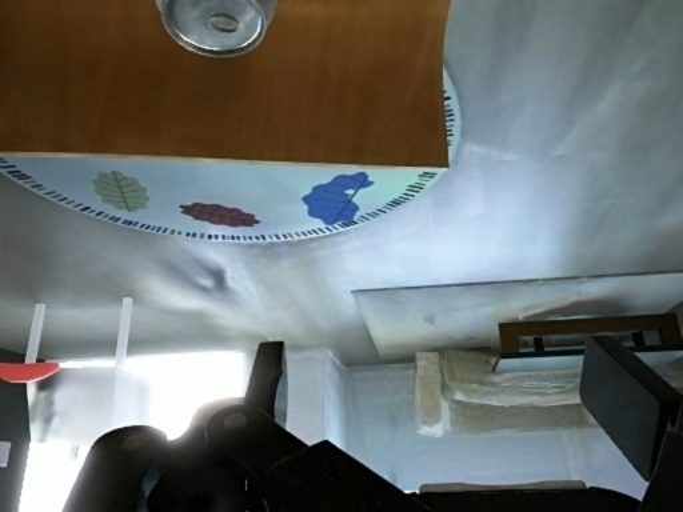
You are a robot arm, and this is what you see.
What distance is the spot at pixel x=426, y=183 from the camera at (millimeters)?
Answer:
1917 millimeters.
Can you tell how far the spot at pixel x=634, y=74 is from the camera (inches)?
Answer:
55.7 inches.
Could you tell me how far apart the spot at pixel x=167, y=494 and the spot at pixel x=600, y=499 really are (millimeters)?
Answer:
77 millimeters.
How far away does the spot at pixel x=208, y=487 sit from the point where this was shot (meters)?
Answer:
0.107 meters.
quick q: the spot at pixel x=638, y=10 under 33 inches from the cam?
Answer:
No.
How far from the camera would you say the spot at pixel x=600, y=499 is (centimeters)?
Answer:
9.4 centimeters.
